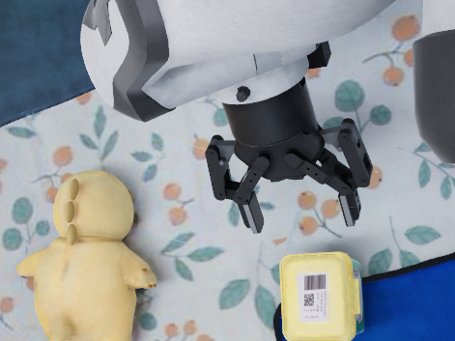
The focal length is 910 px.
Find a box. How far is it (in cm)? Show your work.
Location: (322, 304)
Endpoints: (281, 300), (363, 296)
Size in pixels = √((363 − 281)² + (300 − 296)²) = 82 px
True size ≈ 8.7 cm
Distance from the camera = focal length × true size ÷ size in pixels = 910 × 8.7 ÷ 82 = 96.5 cm
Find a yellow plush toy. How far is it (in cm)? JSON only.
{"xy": [71, 280], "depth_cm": 99.2}
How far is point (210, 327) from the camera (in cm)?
102.6
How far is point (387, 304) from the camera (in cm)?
93.4
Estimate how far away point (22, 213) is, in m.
1.157
